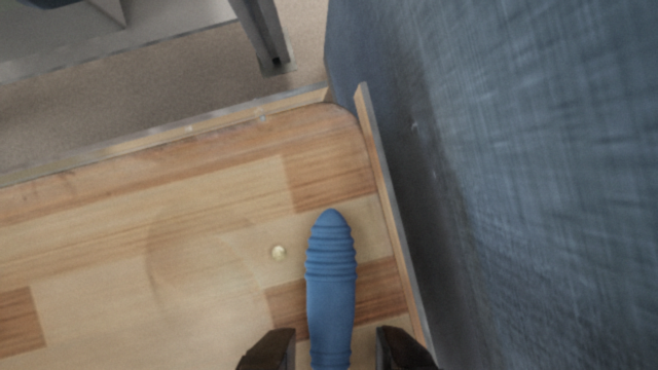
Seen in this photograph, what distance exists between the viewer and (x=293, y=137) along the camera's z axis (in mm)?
201

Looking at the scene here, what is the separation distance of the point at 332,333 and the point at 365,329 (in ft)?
0.08

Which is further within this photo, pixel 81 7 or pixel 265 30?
pixel 265 30

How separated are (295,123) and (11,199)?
0.14 metres

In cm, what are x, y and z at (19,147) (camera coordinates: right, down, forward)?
(-51.7, -6.3, 70.6)

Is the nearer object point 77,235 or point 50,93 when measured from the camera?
point 77,235

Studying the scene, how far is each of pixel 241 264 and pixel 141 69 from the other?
0.62 metres

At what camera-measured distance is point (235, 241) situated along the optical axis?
202mm

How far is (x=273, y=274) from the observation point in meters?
0.20

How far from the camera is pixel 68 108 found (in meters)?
0.71

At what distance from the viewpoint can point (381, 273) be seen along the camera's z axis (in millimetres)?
204

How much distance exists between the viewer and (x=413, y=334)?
20.5 cm

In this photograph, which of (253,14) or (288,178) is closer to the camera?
(288,178)

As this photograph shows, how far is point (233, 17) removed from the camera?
517mm

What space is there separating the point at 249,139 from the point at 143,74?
0.60 metres

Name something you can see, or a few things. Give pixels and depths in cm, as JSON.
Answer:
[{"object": "spoon", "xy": [334, 288], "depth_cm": 18.6}]

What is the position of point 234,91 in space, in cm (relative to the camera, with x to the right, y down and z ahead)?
(-15.8, -15.6, 70.9)

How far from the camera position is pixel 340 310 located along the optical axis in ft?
0.61
